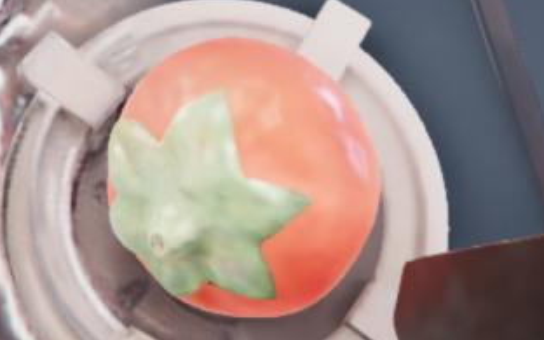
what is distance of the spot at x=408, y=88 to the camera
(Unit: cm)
15.8 cm
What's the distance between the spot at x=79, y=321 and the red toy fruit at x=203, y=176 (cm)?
4.3 cm
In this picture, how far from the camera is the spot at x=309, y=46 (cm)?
14.7 cm
